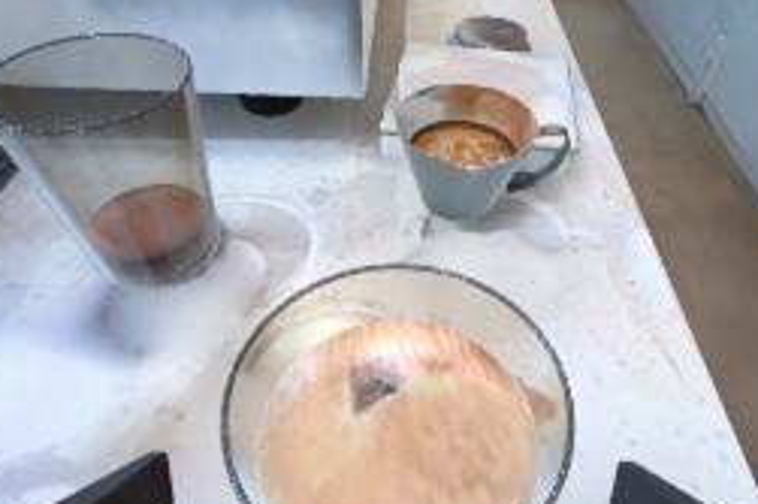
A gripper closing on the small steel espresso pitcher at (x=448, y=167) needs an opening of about 0.07 meters.
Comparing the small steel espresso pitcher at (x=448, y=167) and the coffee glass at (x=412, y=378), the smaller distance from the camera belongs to the coffee glass.
